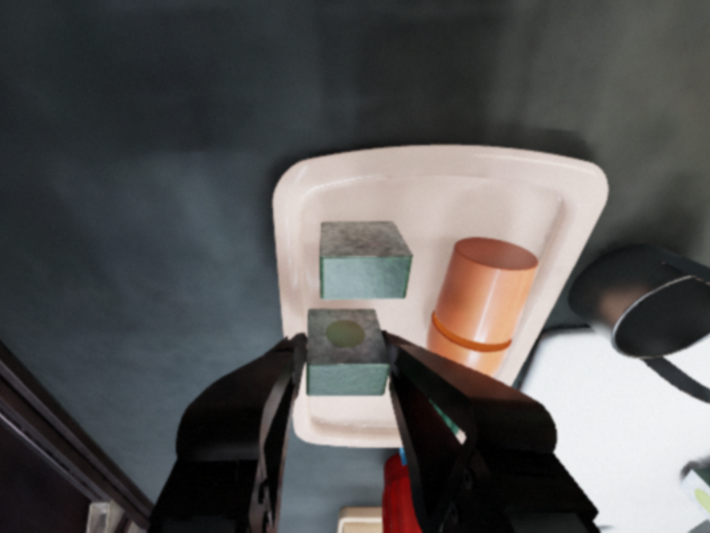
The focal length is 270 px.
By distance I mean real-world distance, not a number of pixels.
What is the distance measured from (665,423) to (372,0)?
35.5 centimetres

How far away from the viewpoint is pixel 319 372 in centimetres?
11.6

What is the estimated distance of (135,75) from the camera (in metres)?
0.100

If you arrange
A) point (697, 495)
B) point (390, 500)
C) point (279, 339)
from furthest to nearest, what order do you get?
point (697, 495)
point (390, 500)
point (279, 339)

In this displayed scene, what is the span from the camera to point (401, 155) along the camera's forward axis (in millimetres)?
113

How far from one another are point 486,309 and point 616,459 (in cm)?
27.5

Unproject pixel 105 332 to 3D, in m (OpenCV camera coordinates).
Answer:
(-0.163, 0.043, 0.161)

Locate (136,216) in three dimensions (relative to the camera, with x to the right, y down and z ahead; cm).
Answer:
(-11.2, -2.5, 12.7)

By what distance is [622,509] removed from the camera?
0.333 m

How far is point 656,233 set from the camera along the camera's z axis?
6.41 inches

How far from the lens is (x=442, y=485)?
9.2cm

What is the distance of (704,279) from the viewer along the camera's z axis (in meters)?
0.133

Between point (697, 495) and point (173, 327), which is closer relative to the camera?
point (173, 327)

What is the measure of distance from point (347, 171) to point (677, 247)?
7.40 inches

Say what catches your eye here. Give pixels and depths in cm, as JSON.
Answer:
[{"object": "sushi slice", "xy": [343, 349], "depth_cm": 12.3}, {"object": "dark metal container", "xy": [676, 316], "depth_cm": 17.2}]

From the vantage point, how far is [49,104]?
3.96 inches

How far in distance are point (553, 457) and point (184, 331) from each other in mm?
185

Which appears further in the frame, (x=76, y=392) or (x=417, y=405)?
(x=76, y=392)
